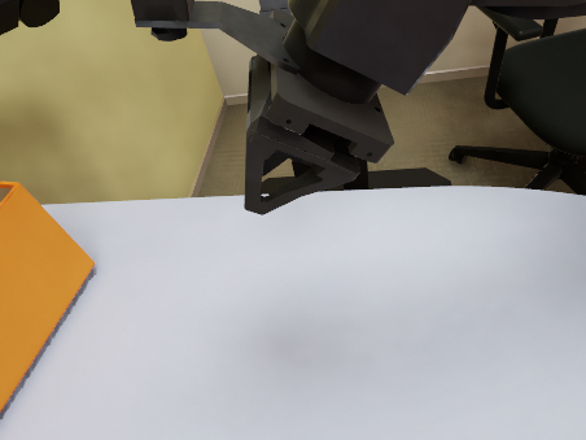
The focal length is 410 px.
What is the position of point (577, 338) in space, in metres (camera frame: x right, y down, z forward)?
(0.264, 0.109, 0.381)

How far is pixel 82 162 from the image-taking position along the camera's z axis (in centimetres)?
103.5

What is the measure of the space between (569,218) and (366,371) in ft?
0.971

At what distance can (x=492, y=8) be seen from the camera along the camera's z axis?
19.0 cm

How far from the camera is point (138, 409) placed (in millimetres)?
409

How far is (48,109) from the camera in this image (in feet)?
3.059

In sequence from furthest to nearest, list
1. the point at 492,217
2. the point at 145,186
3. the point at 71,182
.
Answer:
the point at 145,186
the point at 71,182
the point at 492,217

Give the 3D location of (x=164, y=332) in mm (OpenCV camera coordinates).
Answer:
(-145, 127, 461)

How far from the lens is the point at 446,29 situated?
170mm

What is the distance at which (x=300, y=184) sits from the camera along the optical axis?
24.6 cm

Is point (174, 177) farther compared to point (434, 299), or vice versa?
point (174, 177)

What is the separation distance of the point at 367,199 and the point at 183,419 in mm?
332

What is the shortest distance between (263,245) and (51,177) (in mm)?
675

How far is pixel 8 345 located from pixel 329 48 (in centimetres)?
44.8

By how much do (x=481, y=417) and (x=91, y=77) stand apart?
1.153 meters

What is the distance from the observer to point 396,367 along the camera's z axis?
39.2 cm

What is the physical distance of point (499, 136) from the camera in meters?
1.607

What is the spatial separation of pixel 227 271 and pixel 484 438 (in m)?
0.310

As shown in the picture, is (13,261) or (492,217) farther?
(492,217)

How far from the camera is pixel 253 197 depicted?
0.257m

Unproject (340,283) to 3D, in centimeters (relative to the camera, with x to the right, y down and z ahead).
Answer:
(5.3, 7.2, 46.3)

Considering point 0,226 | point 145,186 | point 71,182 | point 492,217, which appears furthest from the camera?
point 145,186

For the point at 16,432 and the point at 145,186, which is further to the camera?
the point at 145,186
